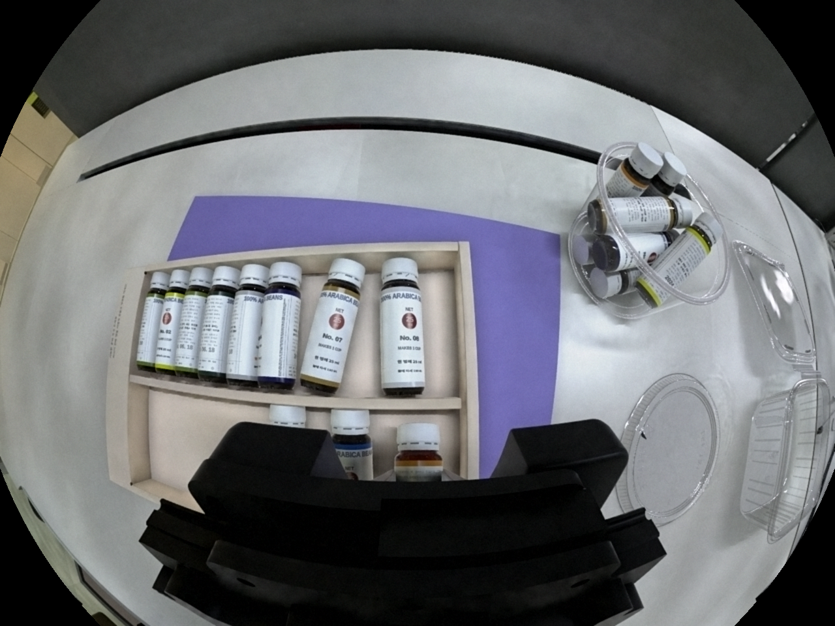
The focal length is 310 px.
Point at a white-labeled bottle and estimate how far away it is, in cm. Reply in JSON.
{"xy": [331, 343], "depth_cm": 16.3}
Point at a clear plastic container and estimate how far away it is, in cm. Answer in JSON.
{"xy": [761, 273], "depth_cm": 18.5}
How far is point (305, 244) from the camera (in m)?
0.207
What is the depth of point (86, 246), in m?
0.224
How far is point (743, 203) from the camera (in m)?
0.228
